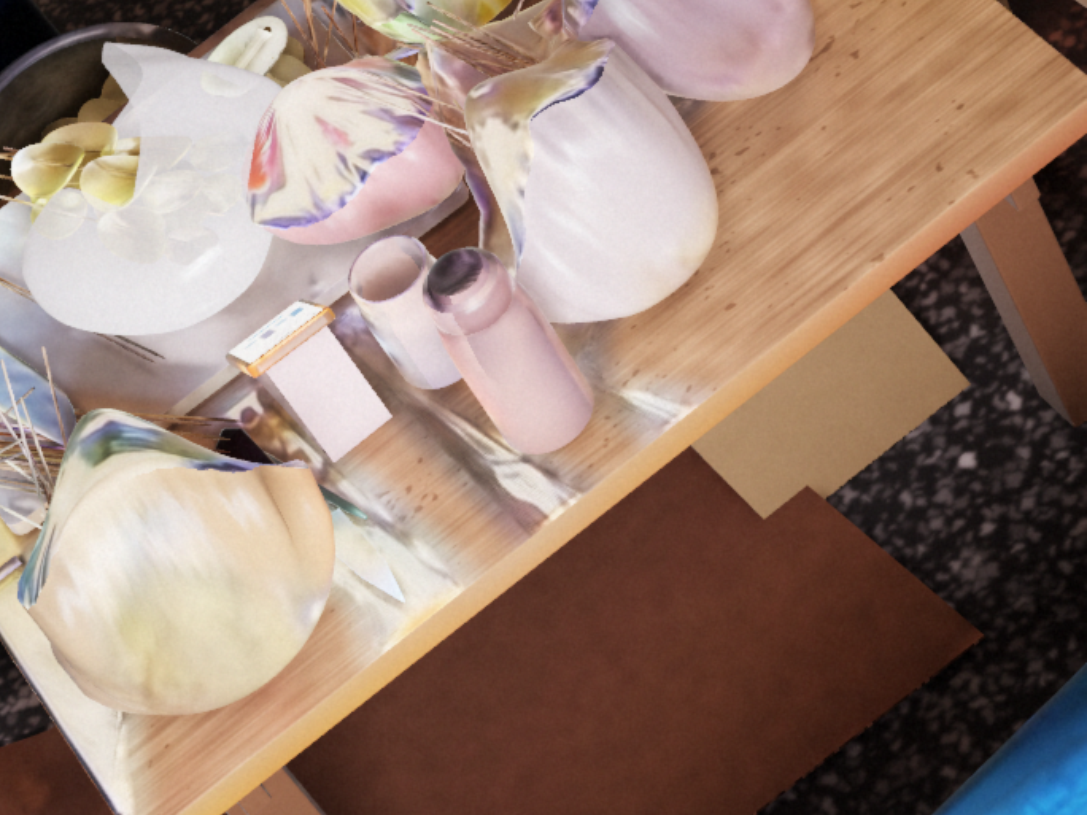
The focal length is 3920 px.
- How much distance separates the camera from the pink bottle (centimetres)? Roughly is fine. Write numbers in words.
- Two hundred seventy-five centimetres.
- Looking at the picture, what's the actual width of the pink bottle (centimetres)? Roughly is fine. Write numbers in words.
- Seven centimetres.
